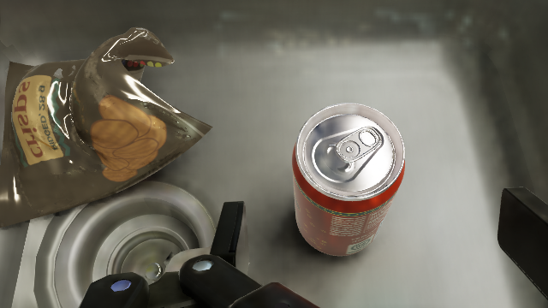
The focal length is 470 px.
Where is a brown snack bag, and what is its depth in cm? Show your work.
Location: (56, 150)
Opposite edges: (74, 59), (111, 194)
Size in the image = sqrt((111 - 74)^2 + (194 - 59)^2) = 140 px
Physical size ≈ 10.1 cm
Distance from the camera = focal length * physical size / size in the image = 470 * 10.1 / 140 = 33.9 cm
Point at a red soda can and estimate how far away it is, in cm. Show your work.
Location: (333, 174)
Opposite edges: (292, 179), (402, 179)
Size in the image = 402 - 292 = 110 px
Physical size ≈ 5.4 cm
Distance from the camera = focal length * physical size / size in the image = 470 * 5.4 / 110 = 23.1 cm
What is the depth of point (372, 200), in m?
0.223
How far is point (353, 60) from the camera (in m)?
0.373
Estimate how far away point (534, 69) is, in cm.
32.1
